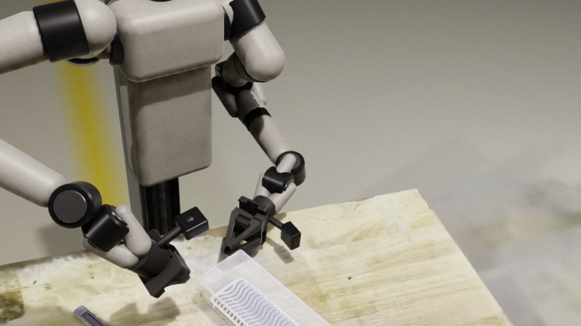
Seen from the camera, the surface at [241, 11] lies at a depth of 118.2 centimetres.
The camera sees the silver box cutter near [94, 323] at a depth of 114.4 centimetres.
The actual distance between the surface at [72, 204] and the translucent plastic lid near [247, 284] is close to 39.6 centimetres.
The photo places the translucent plastic lid near [247, 284] at a depth of 115.5 centimetres.
In this image, the depth of the surface at [158, 23] is roughly 106.5 centimetres.
In the real scene, the surface at [157, 240] and the silver box cutter near [94, 323] are separated by 25.6 centimetres, point to point.
Measured from the camera, the surface at [133, 39] is 105.7 centimetres away.
The extra depth of the surface at [157, 240] over the surface at [72, 204] is 13.7 centimetres.
